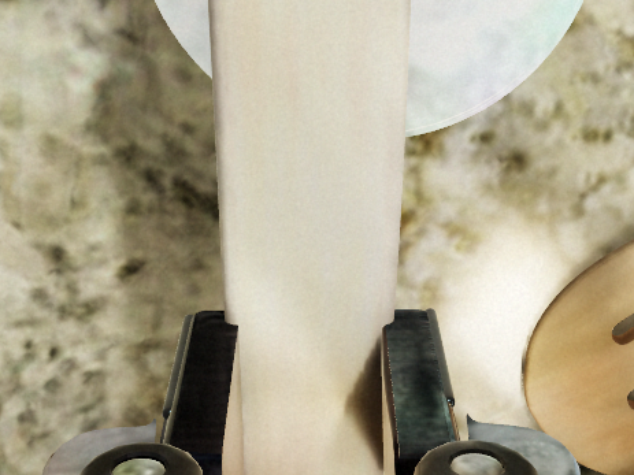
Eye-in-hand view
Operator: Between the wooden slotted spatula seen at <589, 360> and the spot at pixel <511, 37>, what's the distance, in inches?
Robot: roughly 4.8 inches
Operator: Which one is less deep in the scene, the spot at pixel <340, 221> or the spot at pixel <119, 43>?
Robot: the spot at pixel <340, 221>
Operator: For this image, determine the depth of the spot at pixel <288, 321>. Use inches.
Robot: roughly 5.9 inches
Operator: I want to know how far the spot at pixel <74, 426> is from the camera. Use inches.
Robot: roughly 11.5 inches
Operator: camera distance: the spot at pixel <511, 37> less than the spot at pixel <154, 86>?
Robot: yes
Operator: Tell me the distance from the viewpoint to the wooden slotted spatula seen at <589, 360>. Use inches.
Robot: roughly 10.9 inches
